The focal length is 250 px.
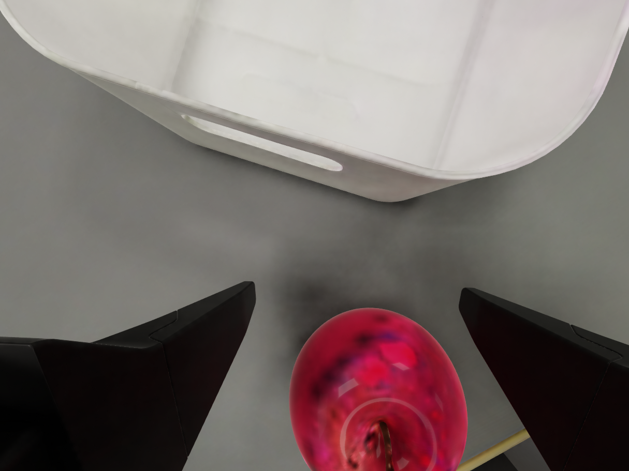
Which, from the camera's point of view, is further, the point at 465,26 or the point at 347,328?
the point at 465,26

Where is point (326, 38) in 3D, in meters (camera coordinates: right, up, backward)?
(0.008, 0.127, -0.164)

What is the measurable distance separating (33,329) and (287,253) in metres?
0.182

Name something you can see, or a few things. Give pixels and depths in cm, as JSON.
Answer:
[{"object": "red apple", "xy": [398, 408], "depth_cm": 9.3}]

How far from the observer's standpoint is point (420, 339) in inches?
4.20

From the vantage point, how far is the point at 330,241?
0.165 m

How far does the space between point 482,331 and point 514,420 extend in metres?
0.132

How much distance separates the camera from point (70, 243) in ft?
0.576

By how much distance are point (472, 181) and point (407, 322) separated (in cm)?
10.6

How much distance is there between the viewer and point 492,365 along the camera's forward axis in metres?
0.082

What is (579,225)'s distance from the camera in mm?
156

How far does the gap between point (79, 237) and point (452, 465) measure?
24.4cm

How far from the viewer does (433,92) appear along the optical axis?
0.160m

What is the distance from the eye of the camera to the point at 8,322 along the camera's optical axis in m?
0.178

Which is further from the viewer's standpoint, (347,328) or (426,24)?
(426,24)

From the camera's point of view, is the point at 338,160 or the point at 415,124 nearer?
the point at 338,160

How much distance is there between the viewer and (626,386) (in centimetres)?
4.7

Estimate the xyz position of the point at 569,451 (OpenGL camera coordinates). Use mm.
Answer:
(61, -52, -58)
